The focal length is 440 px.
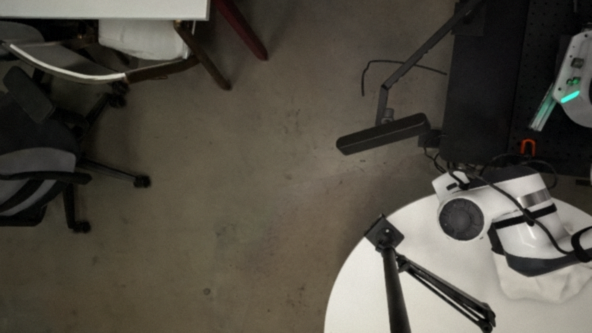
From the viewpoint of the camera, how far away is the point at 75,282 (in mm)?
2202

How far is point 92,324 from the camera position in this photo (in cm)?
219.7

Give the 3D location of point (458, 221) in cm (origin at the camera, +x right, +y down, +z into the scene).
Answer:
(25.9, 8.8, 69.7)

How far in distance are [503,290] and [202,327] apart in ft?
4.76

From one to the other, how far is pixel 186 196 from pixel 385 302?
116.8 centimetres

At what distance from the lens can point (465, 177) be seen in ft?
2.72

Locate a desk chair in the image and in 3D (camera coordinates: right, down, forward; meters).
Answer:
(50, 171), at (-0.902, 0.018, 1.602)

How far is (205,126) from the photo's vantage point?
204.5 centimetres

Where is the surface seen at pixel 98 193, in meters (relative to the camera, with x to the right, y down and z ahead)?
(-0.979, 0.135, 2.157)

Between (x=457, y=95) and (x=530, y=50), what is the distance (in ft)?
0.65

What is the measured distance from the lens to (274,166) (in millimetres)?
1997

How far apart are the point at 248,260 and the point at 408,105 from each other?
101.1 cm

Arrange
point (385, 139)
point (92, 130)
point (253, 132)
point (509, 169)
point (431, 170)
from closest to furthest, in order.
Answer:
point (509, 169), point (385, 139), point (431, 170), point (253, 132), point (92, 130)

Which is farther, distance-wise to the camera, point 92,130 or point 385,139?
point 92,130

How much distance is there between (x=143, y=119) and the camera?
6.880 ft

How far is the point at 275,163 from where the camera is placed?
1995 mm

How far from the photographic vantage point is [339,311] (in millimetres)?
1259

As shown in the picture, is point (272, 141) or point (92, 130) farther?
point (92, 130)
